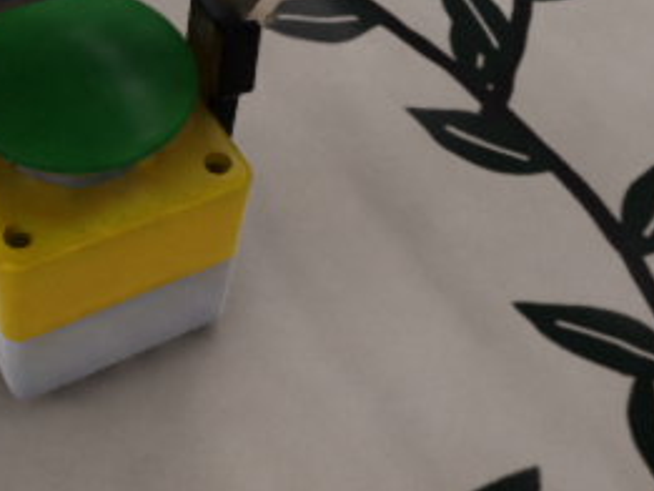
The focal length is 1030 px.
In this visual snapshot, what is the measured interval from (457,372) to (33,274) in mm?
142

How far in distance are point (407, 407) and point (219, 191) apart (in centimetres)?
9.7

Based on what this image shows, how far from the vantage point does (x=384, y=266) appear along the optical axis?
341mm

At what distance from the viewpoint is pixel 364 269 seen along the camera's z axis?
0.34 m

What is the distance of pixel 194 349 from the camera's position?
306 millimetres

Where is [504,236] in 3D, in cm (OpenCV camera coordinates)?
(6.0, -0.3, 36.0)

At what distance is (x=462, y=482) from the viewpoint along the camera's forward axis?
29.9cm

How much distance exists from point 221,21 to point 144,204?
48 mm

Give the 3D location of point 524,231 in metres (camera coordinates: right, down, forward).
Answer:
(0.067, -0.004, 0.363)

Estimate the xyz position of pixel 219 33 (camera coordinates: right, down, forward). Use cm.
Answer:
(-2.6, -5.1, 24.9)

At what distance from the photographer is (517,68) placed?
1.335ft

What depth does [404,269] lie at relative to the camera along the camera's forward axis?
0.34 m

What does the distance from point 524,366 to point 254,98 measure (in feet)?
0.43

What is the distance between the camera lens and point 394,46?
0.40 metres

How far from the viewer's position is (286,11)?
0.39 m

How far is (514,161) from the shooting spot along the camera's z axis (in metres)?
0.38

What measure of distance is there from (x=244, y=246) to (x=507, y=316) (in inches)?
3.45
